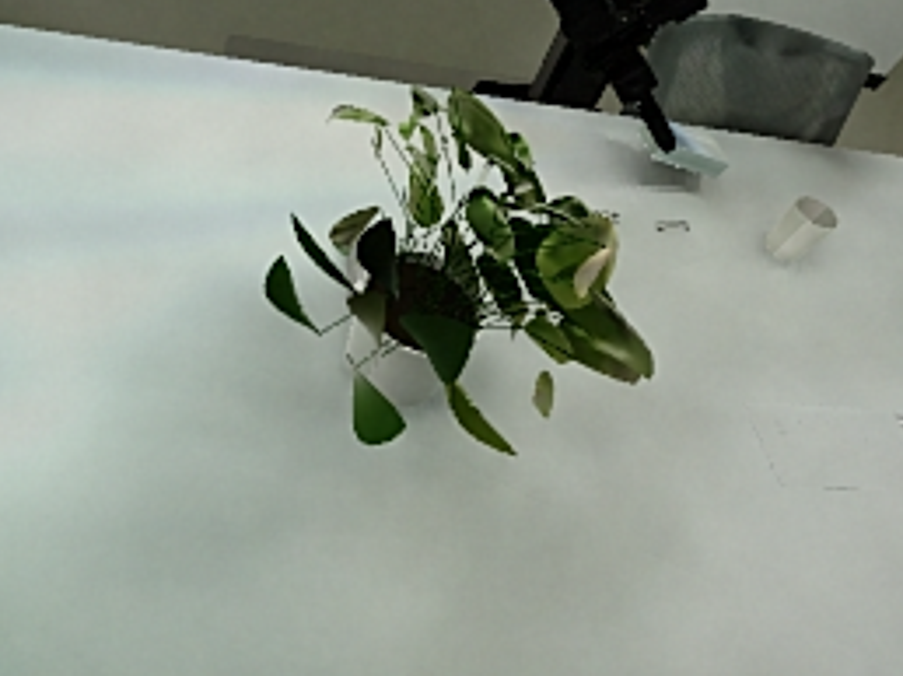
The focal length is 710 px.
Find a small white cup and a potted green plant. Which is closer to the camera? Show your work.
Small white cup: pixel (810, 215), depth: about 108.3 cm
Potted green plant: pixel (404, 366), depth: about 70.3 cm
Compare the depths: 70.3 < 108.3
Closer: potted green plant
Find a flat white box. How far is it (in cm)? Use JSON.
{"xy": [691, 152], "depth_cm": 109.0}
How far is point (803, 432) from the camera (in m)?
0.880
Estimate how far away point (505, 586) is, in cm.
68.3
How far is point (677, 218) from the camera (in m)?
1.102
